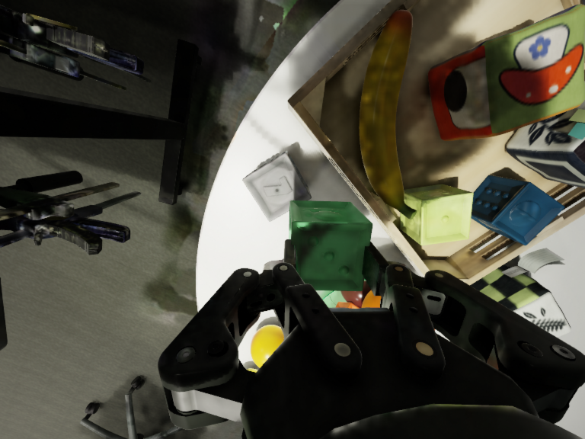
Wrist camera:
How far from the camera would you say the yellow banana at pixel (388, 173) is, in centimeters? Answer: around 24.6 centimeters
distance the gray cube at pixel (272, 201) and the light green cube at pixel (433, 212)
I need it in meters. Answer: around 0.177 meters
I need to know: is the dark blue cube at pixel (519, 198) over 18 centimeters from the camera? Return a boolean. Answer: true
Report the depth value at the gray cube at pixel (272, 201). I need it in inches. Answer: around 9.8 inches
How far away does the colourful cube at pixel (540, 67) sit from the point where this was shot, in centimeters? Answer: around 18.1 centimeters
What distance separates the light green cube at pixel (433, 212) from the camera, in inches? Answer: around 9.8 inches
